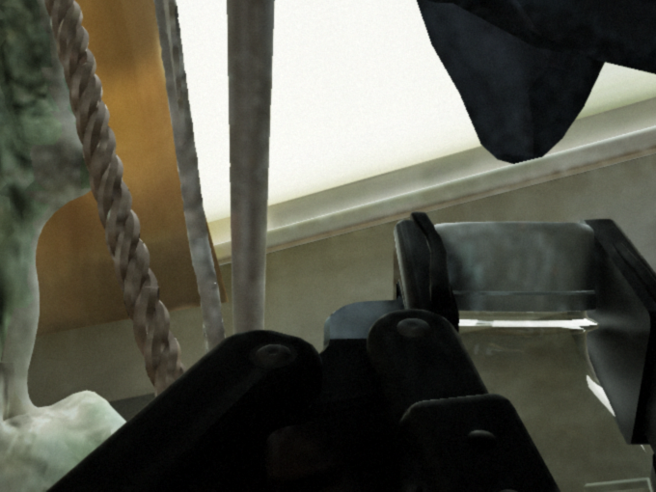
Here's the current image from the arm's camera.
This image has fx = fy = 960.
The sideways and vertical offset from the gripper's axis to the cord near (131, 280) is 4 inches left and 2 inches down.
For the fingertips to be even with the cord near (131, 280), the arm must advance 5 inches.
